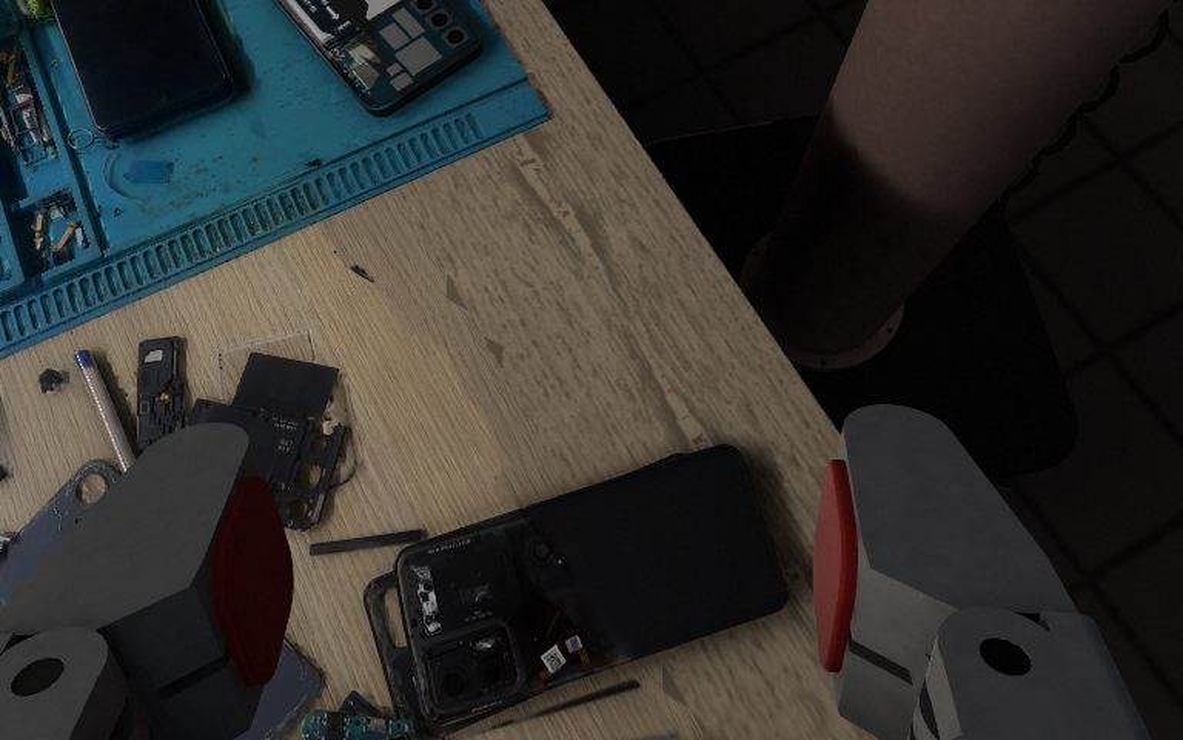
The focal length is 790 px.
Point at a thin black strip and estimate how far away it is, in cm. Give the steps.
Pixel: (351, 546)
Endpoints: (309, 550), (421, 534)
Apparent span = sqrt((421 - 309)^2 + (550 - 534)^2) = 113 px
True span: about 5.0 cm
Depth = focal length * true span / apparent span = 790 * 5.0 / 113 = 35.0 cm
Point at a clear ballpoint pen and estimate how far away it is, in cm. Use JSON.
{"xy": [108, 410], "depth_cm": 36.9}
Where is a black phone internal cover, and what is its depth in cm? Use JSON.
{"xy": [290, 386], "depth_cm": 37.7}
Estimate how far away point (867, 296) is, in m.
0.747
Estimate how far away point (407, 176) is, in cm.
41.4
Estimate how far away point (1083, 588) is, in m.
1.072
